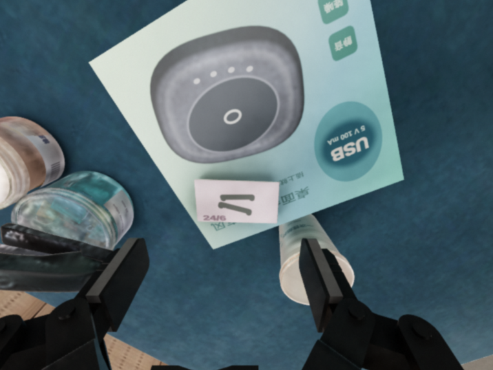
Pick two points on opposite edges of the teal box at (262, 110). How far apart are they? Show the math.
True size ≈ 16.2 cm
Opposite edges: (162, 173), (377, 38)
Size in pixels = √((377 − 162)² + (173 − 38)²) = 254 px
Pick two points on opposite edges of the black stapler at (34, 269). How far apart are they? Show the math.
True size ≈ 5.9 cm
Opposite edges: (32, 291), (38, 230)
Size in pixels = √((38 − 32)² + (291 − 230)²) = 61 px
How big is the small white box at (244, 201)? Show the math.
True size ≈ 5.8 cm
Opposite edges: (195, 200), (278, 202)
Size in pixels = √((278 − 195)² + (202 − 200)²) = 83 px
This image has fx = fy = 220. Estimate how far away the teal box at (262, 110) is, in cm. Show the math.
Depth = focal length × true size / size in pixels = 220 × 16.2 / 254 = 14.0 cm
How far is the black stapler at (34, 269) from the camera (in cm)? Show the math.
Depth = focal length × true size / size in pixels = 220 × 5.9 / 61 = 21.3 cm
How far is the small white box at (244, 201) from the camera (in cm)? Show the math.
Depth = focal length × true size / size in pixels = 220 × 5.8 / 83 = 15.4 cm
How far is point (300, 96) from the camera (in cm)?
14.0
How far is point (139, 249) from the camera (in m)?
0.114
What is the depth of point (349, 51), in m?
0.129
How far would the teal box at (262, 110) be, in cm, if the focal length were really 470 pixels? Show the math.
Depth = focal length × true size / size in pixels = 470 × 16.2 / 254 = 30.0 cm
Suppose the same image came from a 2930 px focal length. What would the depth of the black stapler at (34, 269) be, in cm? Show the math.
Depth = focal length × true size / size in pixels = 2930 × 5.9 / 61 = 283.4 cm
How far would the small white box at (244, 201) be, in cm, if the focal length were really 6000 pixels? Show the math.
Depth = focal length × true size / size in pixels = 6000 × 5.8 / 83 = 419.3 cm
